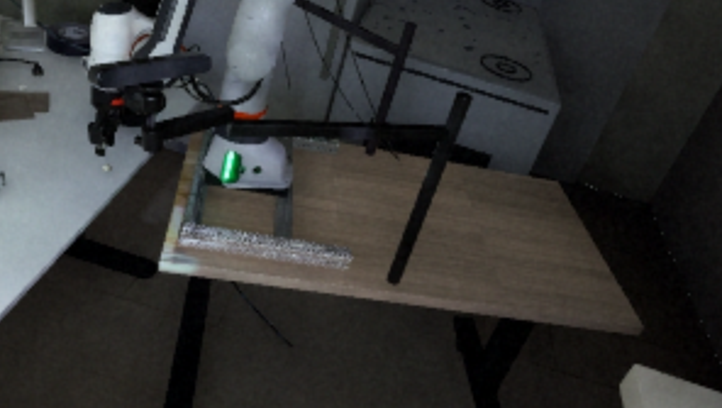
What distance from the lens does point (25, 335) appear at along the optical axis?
200.6 cm

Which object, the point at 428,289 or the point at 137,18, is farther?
the point at 428,289

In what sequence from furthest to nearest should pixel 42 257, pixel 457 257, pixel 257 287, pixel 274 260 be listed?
pixel 257 287 → pixel 457 257 → pixel 274 260 → pixel 42 257

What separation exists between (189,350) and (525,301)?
977 millimetres

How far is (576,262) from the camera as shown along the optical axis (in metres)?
1.763

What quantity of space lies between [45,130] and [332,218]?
2.490 ft

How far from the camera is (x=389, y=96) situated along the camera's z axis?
5.944 feet

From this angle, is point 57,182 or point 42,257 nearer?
point 42,257

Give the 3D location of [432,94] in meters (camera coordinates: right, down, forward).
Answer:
(0.252, -0.386, 2.262)

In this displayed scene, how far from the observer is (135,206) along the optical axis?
260.9 cm

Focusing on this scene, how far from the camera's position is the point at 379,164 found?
189.7 cm

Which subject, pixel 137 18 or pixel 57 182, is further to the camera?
pixel 57 182

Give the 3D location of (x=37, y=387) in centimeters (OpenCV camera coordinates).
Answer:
(-93.2, 52.4, 188.6)

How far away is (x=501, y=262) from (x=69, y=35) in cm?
148.0

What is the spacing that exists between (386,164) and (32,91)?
3.296 ft

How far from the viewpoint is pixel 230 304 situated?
2.335 m

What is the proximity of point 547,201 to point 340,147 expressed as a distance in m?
0.646

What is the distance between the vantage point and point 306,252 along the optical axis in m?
1.450

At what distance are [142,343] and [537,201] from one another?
51.88 inches

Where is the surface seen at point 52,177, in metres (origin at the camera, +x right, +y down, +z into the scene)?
(-0.711, -0.063, 1.474)

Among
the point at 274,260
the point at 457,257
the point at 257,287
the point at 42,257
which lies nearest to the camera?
the point at 42,257

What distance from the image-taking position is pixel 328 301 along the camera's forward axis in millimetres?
2477

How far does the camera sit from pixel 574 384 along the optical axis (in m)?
2.482
